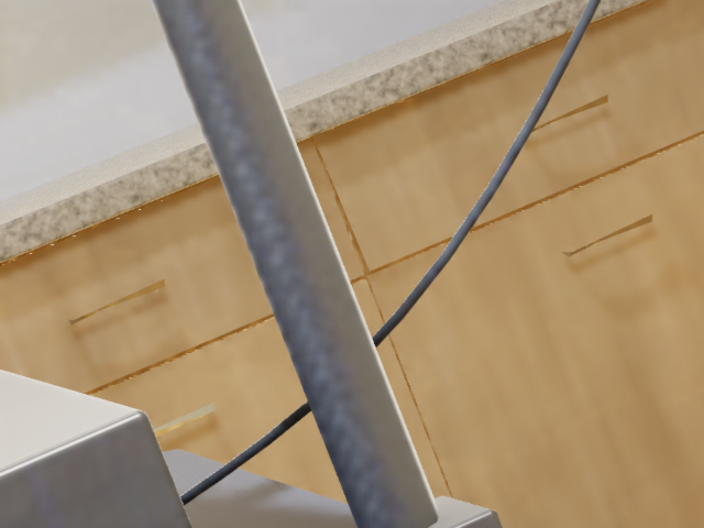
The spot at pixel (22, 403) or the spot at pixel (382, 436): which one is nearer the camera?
spot at pixel (382, 436)

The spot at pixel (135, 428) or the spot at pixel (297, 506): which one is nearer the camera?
spot at pixel (135, 428)

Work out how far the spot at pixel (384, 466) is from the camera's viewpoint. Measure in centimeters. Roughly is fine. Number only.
96

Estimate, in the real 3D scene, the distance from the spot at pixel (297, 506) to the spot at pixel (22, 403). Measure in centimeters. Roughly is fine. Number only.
13

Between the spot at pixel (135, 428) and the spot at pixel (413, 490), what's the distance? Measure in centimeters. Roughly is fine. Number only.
11

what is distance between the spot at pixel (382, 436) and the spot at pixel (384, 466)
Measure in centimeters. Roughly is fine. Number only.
1

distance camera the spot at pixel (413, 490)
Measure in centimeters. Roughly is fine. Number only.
97

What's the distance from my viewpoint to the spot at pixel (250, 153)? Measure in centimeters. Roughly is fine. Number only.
95

